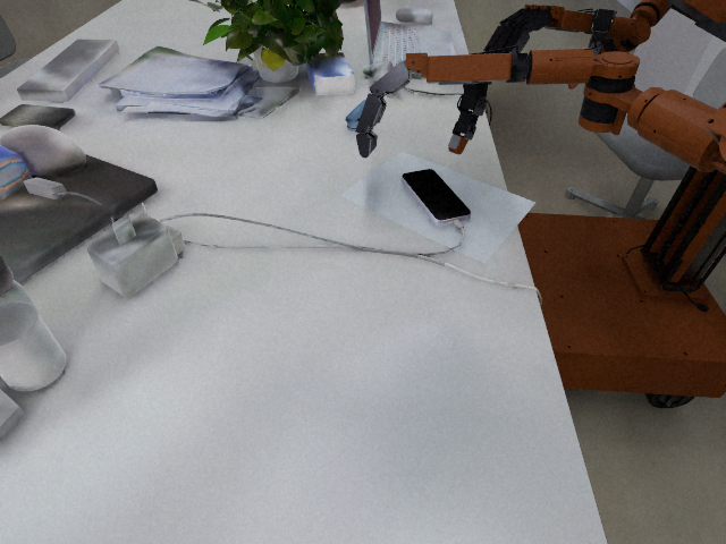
which is nearer, the black rectangular slab seen at (422, 192) or the spot at (123, 81)
the black rectangular slab seen at (422, 192)

Give the depth of the spot at (43, 228) relative to the camera. In centimeters, please. A rough figure will do.
about 75 cm

Compare the white paper sheet seen at (488, 236) with the white power adapter block seen at (132, 260): which one is closer to the camera?
the white power adapter block

How far from the camera would you say the green potted plant seen at (271, 27) is, in centimeters? A rough figure will do.
about 112 cm

The spot at (649, 440) vs the spot at (572, 176), which is nearer the lens?
the spot at (649, 440)

Work out how far the spot at (678, 443) is from the camera's viewpoint. In centimeters, please. A rough figure will do.
about 135 cm

How far is the spot at (123, 81) from the black rectangular slab seen at (422, 192), in centimeters? A rough figure will do.
about 80 cm

Distance of the spot at (582, 295) from camera < 70 cm? Reply YES or NO.
NO

